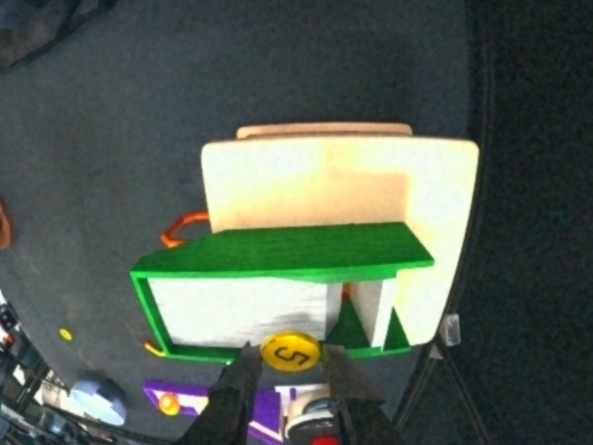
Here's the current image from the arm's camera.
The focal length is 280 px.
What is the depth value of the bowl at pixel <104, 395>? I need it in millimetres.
Roughly 354 mm from the viewpoint.
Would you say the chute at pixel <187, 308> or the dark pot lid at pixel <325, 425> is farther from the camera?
The dark pot lid is further away.
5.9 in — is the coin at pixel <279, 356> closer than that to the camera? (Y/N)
Y
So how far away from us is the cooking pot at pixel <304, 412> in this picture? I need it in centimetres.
It's roughly 33 cm from the lens.
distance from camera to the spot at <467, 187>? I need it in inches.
About 5 in from the camera.
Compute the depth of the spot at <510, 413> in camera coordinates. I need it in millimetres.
I'd say 168 mm.
